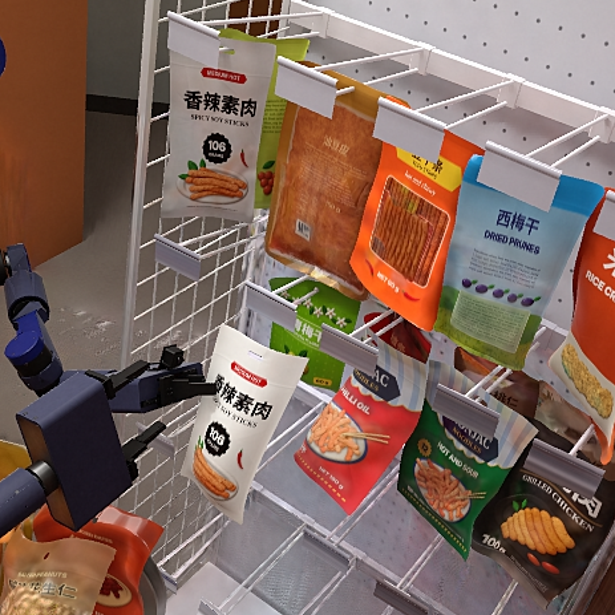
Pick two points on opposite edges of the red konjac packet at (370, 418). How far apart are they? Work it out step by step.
Physical span: about 11.2 cm
Edges: (334, 397), (407, 439)
Span in pixels = sqrt((407 - 334)^2 + (439 - 397)^2) = 84 px
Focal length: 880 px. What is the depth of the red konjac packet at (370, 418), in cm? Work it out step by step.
Depth = focal length * physical span / span in pixels = 880 * 11.2 / 84 = 117.3 cm
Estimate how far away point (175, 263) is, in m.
1.20
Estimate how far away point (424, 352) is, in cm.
117.6
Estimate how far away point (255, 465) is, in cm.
115.1
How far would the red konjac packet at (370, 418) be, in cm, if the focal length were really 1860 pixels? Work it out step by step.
Depth = focal length * physical span / span in pixels = 1860 * 11.2 / 84 = 248.0 cm
